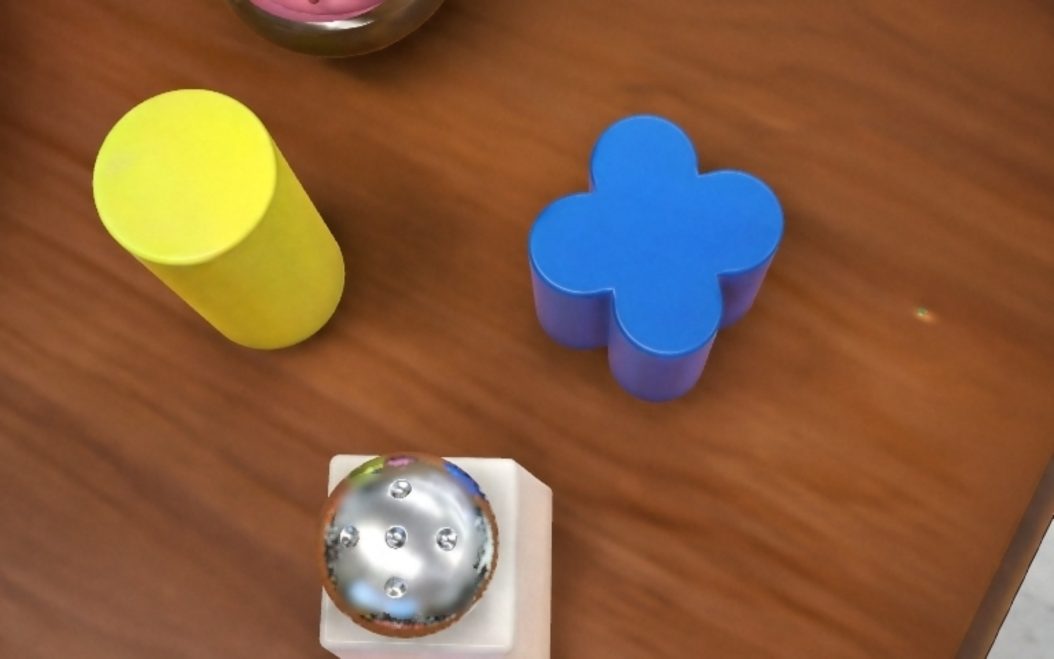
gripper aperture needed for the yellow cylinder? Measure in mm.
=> 29 mm
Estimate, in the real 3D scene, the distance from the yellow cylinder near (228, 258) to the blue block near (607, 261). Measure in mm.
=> 63 mm
